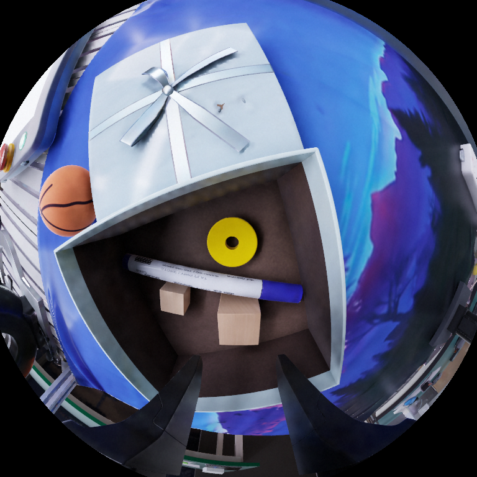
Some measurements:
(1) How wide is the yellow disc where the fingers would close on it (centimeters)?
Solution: Approx. 3.6 centimetres
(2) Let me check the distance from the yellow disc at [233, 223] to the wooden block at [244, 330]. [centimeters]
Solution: Approx. 7.6 centimetres
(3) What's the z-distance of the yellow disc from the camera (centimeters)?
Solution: Approx. 12.2 centimetres
